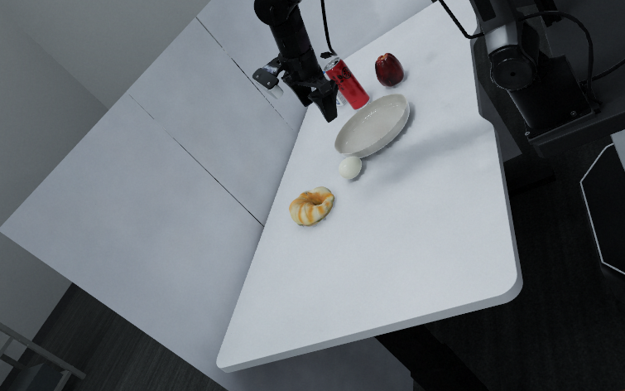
3D dist the beige plate located at (x=358, y=137) to the red soda can located at (x=332, y=71) (feet) = 0.7
the beige plate located at (x=358, y=137) distance to camera (feet) = 4.0
the red soda can located at (x=332, y=71) z-depth (feet) = 4.2
depth reading for the yellow orange bread located at (x=307, y=213) (feet) = 3.5
